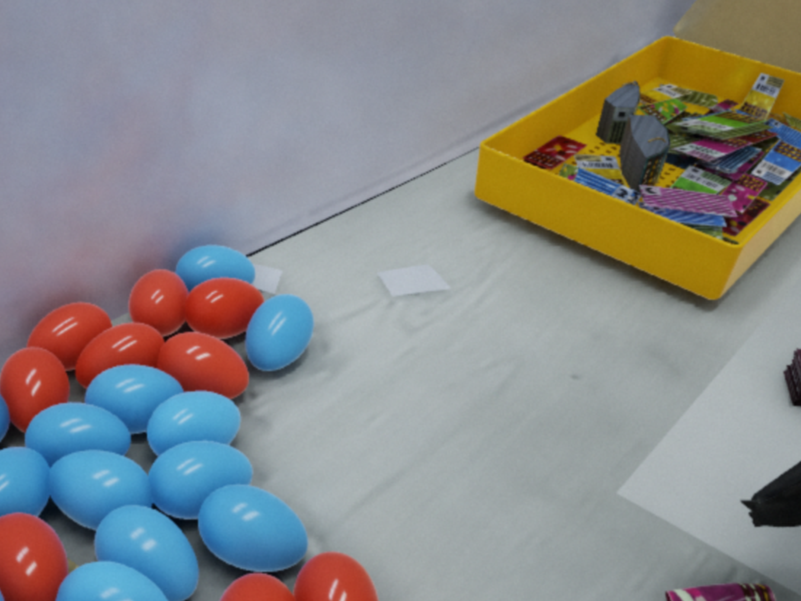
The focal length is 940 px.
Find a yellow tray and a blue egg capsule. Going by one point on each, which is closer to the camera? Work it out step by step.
Yellow tray: pixel (504, 169), depth ≈ 51.3 cm
Blue egg capsule: pixel (283, 315), depth ≈ 41.1 cm
Depths: 41.1 < 51.3
Closer to the camera: blue egg capsule
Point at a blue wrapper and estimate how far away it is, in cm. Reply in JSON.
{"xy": [778, 169], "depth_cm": 56.1}
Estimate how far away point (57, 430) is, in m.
0.352
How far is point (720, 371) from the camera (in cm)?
43.0
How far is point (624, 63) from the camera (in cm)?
62.3
